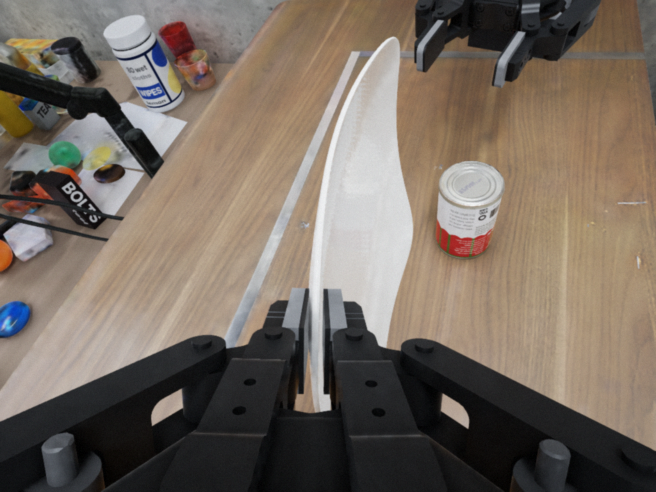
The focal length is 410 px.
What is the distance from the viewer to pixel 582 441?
75mm

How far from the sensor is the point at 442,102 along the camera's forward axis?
67.7cm

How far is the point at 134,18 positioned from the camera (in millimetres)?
988

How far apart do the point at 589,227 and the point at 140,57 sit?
1012mm

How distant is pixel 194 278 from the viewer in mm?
557

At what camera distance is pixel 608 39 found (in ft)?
2.281

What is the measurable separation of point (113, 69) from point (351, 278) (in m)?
1.388

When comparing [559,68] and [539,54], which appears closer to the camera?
[539,54]

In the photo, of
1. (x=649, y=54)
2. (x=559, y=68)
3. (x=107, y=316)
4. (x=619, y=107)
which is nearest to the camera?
(x=107, y=316)

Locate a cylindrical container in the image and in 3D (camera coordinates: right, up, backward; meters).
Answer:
(84,63), at (-0.740, 0.557, -1.248)

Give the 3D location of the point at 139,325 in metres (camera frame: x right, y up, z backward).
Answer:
(-0.244, -0.102, -0.529)

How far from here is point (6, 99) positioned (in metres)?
1.103

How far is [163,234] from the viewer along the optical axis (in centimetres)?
61.5

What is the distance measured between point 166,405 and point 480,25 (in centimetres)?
48.9

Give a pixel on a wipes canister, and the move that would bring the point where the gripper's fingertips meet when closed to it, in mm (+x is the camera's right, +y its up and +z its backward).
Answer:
(139, 50), offset (-446, 494, -830)

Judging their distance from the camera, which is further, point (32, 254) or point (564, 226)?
point (32, 254)

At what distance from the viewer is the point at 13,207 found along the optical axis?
957 mm

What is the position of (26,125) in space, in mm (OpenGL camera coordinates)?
(-852, 340, -1159)

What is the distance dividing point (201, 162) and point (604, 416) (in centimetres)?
64.2

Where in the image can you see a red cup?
[174, 32]
